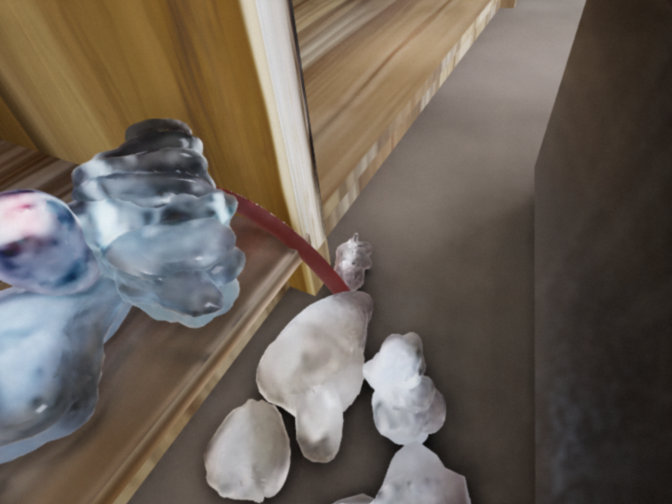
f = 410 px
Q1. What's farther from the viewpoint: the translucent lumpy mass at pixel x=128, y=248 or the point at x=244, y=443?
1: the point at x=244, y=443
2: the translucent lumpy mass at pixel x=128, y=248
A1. 1

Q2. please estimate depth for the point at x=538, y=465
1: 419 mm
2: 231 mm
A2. 2

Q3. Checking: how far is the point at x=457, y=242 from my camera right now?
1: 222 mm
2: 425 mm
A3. 2

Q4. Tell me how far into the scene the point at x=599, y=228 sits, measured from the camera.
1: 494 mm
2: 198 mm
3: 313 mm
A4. 2

